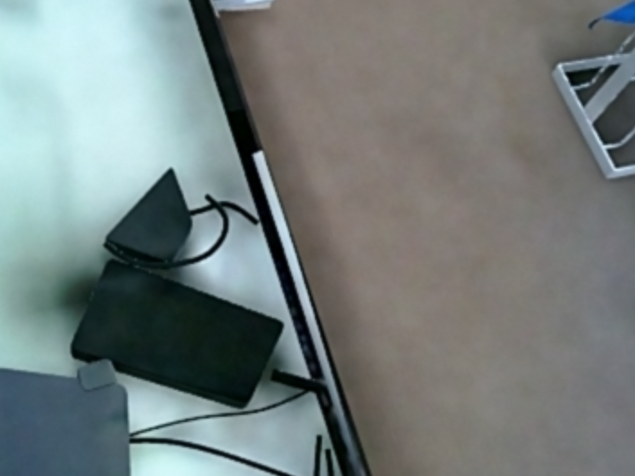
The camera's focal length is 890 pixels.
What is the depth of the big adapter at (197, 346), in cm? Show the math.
Physical size ≈ 15.7 cm
Edge pixels: (86, 305), (264, 371)
Apparent size = √((264 − 86)² + (371 − 305)²) = 190 px
Distance from the camera = focal length × physical size ÷ apparent size = 890 × 15.7 ÷ 190 = 73.5 cm
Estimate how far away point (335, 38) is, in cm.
96.3
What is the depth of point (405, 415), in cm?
75.9
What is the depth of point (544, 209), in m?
0.884
